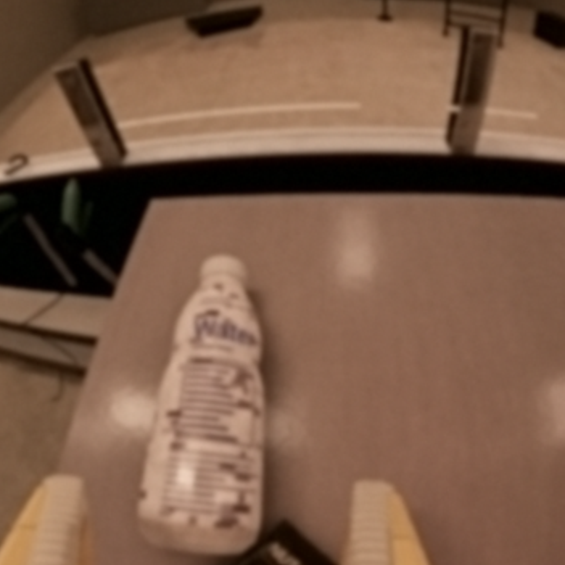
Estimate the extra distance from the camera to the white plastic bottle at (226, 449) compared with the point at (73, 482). 6.2 cm
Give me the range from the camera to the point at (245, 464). 17.0 cm
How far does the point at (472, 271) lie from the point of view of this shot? 28.4 cm
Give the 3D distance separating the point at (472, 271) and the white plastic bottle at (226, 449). 24.1 cm
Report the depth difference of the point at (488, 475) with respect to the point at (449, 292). -8.0 cm
